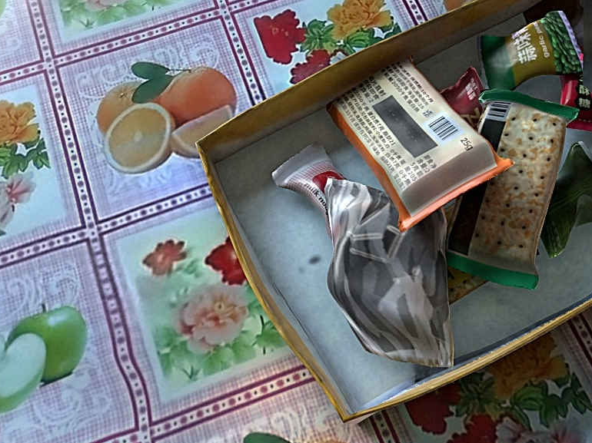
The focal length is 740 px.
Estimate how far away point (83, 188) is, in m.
0.466
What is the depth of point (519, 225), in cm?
40.3
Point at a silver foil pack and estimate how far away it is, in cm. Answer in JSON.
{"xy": [371, 284], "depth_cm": 39.1}
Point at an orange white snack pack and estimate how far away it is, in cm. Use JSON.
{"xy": [439, 157], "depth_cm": 39.6}
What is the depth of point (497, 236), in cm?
40.3
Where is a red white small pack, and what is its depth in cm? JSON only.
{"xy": [294, 176], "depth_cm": 44.5}
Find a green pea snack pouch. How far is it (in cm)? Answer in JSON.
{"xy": [500, 68], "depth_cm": 47.6}
